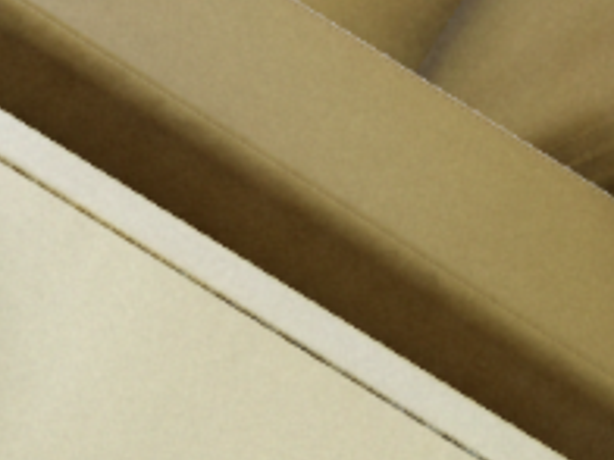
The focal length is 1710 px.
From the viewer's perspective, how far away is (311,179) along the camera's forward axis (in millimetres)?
713

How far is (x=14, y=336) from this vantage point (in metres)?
0.574

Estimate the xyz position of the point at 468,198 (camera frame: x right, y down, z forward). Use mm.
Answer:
(67, -14, 738)

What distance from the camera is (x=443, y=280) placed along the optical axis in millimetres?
713

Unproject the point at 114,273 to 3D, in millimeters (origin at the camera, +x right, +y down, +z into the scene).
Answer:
(-68, 16, 602)

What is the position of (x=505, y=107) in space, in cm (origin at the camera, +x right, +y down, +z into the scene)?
(9.9, -6.2, 87.9)

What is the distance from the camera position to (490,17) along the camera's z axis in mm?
1057

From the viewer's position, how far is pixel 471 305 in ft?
2.340

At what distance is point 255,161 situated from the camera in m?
0.711

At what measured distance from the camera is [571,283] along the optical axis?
0.733 meters

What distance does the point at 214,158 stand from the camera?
713mm

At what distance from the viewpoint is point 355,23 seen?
1103mm
